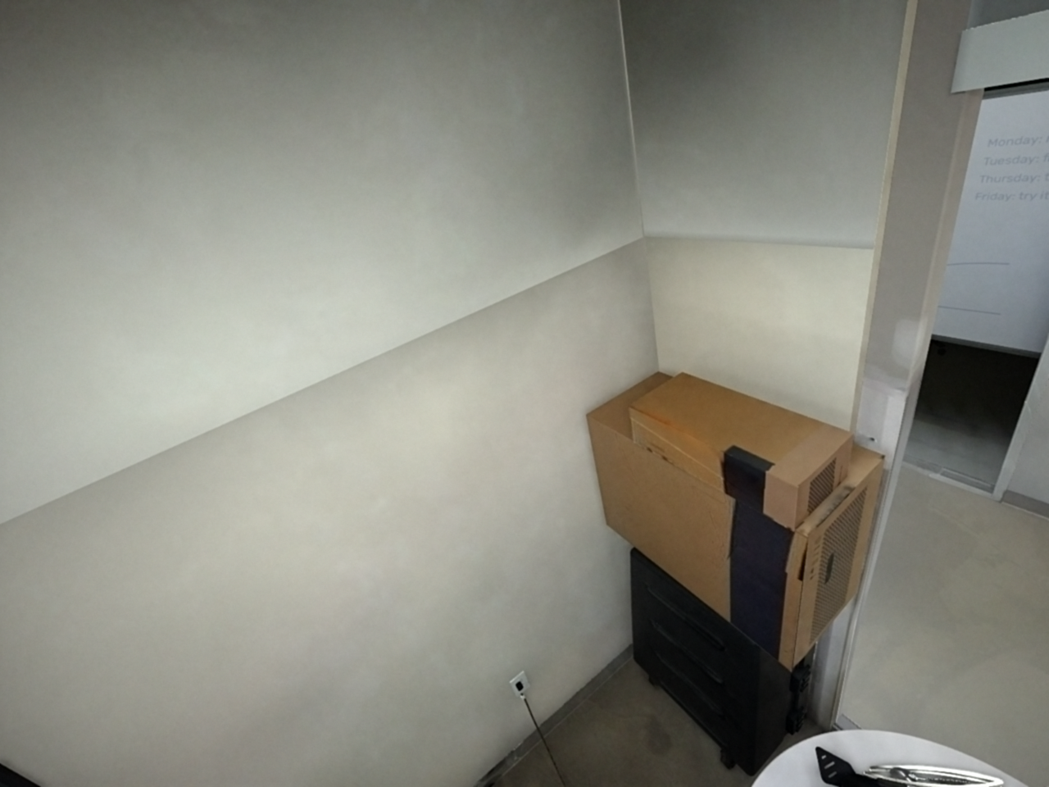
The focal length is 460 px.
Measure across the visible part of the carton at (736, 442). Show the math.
True size ≈ 26.6 cm
Opposite edges: (720, 490), (753, 397)
Size in the image = √((753 - 720)² + (490 - 397)²) = 99 px
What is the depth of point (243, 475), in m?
1.058
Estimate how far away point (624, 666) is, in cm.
226.1
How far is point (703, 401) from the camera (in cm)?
126.0
